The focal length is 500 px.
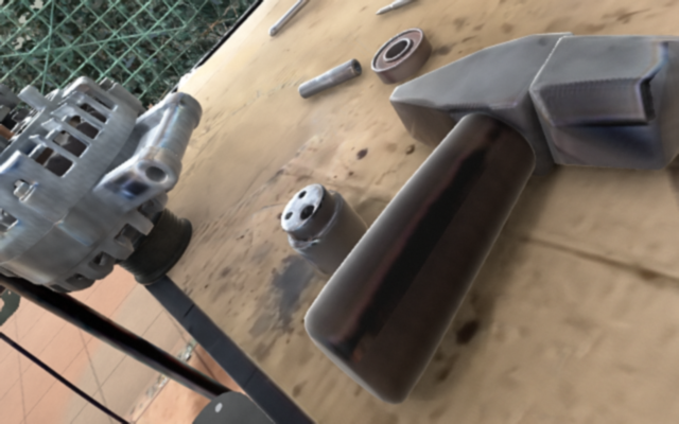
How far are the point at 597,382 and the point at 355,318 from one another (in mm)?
72

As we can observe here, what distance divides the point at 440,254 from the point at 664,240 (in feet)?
0.230

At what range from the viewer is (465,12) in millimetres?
324

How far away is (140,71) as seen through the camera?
0.755 m

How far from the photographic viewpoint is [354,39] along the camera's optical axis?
0.405m

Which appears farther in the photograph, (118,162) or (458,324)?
(118,162)

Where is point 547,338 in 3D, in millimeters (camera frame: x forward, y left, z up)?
(160, -67, -41)

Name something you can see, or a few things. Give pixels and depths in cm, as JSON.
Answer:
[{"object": "bearing", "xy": [408, 54], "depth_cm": 30.7}, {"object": "grey alternator housing", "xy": [80, 159], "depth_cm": 27.3}, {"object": "black cable", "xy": [10, 341], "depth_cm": 66.3}, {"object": "long pole", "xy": [93, 323], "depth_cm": 71.6}, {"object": "hammer", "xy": [473, 110], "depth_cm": 19.3}, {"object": "small metal cylinder", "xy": [342, 72], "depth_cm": 35.6}]

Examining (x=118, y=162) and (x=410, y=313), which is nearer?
(x=410, y=313)

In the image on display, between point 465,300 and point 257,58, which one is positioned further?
point 257,58

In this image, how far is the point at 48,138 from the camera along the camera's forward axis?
0.271m

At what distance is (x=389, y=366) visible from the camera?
5.93 inches

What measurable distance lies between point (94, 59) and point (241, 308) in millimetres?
629

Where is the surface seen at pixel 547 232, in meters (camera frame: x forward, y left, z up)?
(0.184, -0.078, -0.008)

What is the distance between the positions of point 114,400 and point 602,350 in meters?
1.759

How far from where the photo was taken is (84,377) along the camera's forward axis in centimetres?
181.4

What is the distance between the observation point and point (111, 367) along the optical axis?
5.710 feet

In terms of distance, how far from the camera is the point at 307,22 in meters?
0.505
